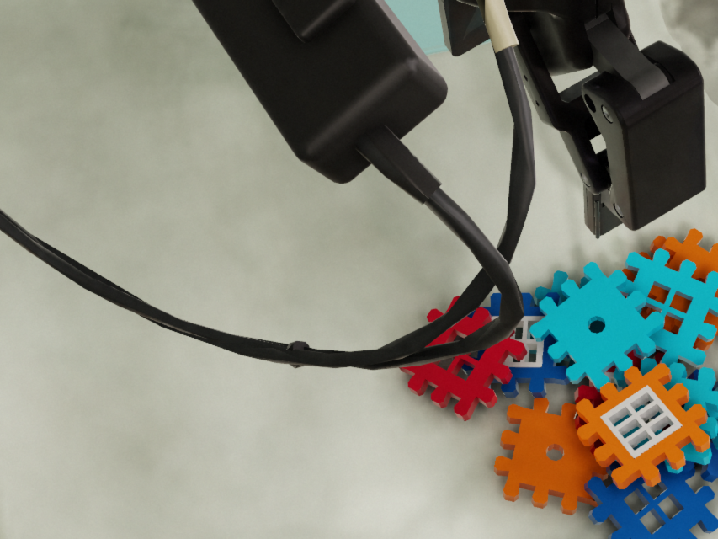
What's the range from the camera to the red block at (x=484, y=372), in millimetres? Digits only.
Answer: 639
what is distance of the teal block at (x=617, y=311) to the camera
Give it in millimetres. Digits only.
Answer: 633
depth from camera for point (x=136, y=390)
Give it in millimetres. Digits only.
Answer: 660
